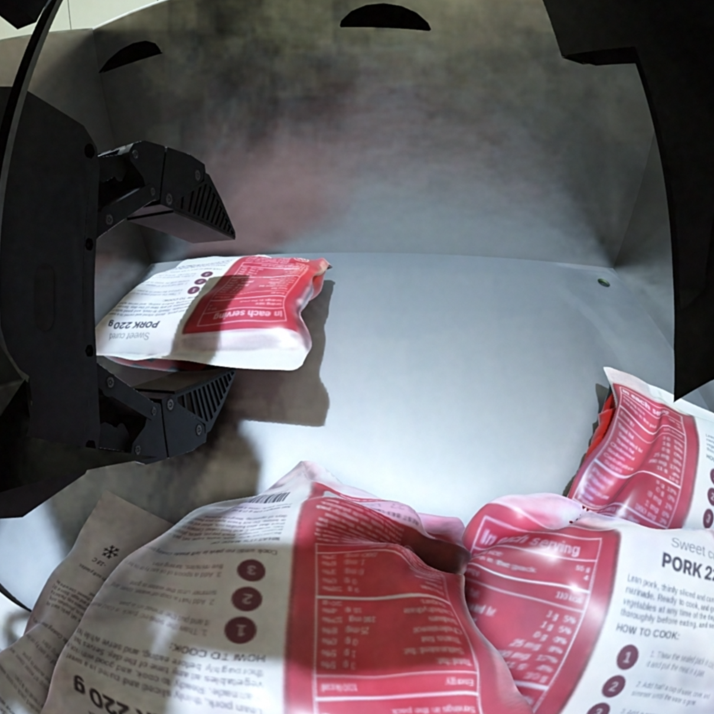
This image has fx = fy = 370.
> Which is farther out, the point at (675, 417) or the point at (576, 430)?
point at (576, 430)
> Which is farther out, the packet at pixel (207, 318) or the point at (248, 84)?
point at (248, 84)
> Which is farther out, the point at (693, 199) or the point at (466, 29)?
point at (466, 29)
